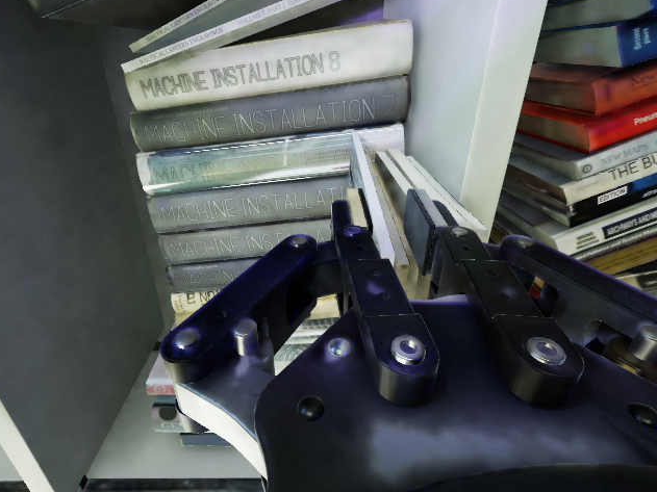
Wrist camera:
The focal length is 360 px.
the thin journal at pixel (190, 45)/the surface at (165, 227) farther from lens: surface at (165, 227)
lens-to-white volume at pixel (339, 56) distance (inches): 11.7
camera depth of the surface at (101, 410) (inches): 18.1
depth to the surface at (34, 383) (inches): 13.5
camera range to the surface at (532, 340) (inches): 2.8
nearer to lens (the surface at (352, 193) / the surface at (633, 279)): surface at (352, 193)
